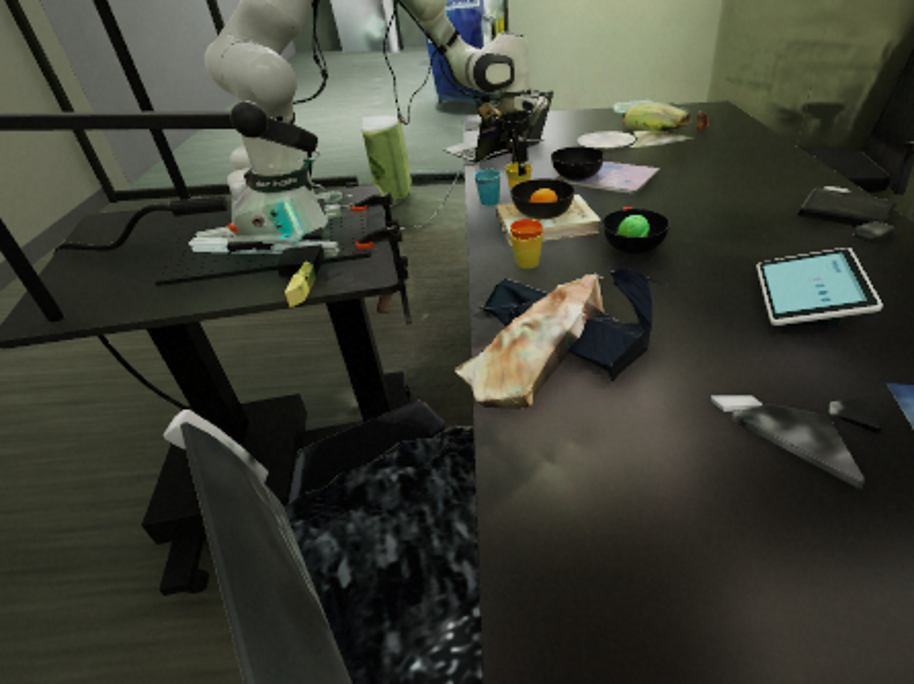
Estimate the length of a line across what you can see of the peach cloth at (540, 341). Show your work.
Real size: about 11.9 cm
Edge pixels: (520, 317), (559, 364)
Size in pixels = sqrt((559 - 520)^2 + (364 - 317)^2) = 61 px
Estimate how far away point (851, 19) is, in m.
2.453
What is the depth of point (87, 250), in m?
1.345
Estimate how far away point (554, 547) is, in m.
0.757
